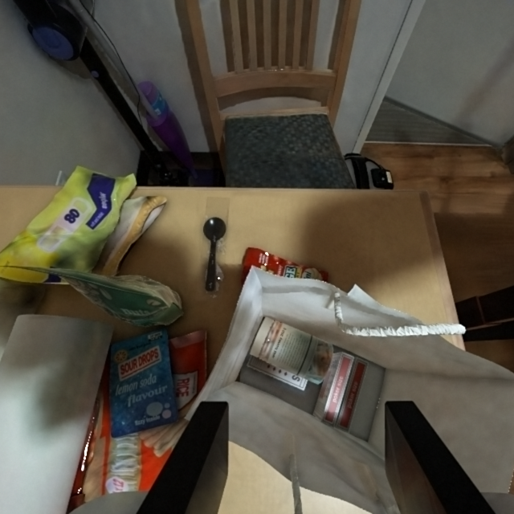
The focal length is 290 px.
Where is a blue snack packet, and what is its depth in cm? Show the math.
Position in the image: (140, 359)
Edges: (132, 338), (145, 429)
Apparent size = sqrt((145 - 132)**2 + (429 - 338)**2) = 92 px
Physical size ~ 12.3 cm
Depth = focal length * physical size / apparent size = 290 * 12.3 / 92 = 38.8 cm
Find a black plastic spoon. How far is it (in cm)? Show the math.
Position in the image: (210, 230)
Edges: (208, 301), (218, 196)
Apparent size = sqrt((218 - 208)**2 + (301 - 196)**2) = 105 px
Physical size ~ 19.2 cm
Depth = focal length * physical size / apparent size = 290 * 19.2 / 105 = 53.0 cm
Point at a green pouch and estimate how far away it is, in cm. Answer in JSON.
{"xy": [140, 307], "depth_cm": 33.4}
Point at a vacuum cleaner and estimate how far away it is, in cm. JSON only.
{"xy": [61, 30], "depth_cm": 71.7}
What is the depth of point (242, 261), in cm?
50.0
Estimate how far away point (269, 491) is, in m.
0.389
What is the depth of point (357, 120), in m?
1.232
